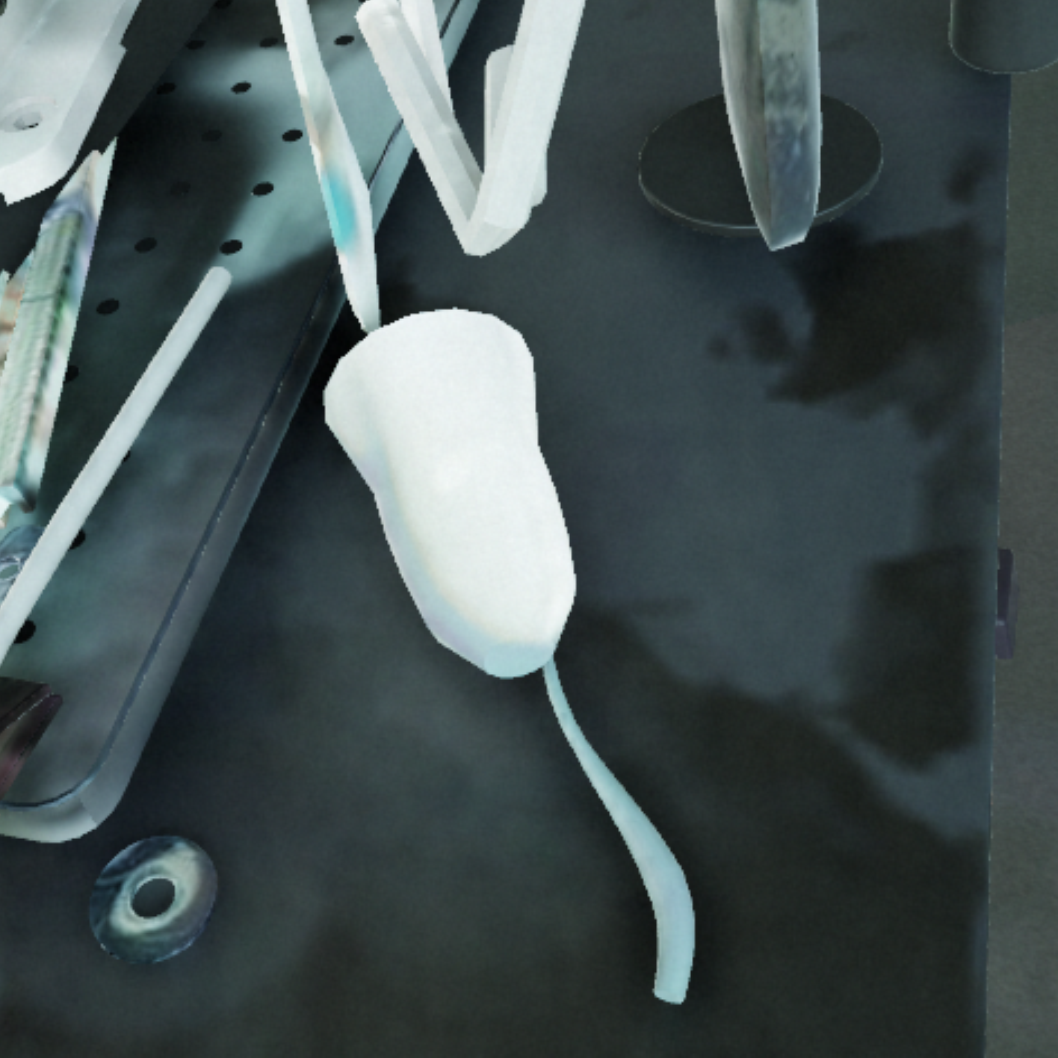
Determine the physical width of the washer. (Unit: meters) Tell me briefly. Something like 0.025 m.
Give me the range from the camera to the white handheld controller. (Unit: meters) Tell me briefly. Around 0.279 m.
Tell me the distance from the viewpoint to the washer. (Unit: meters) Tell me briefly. Around 0.285 m.
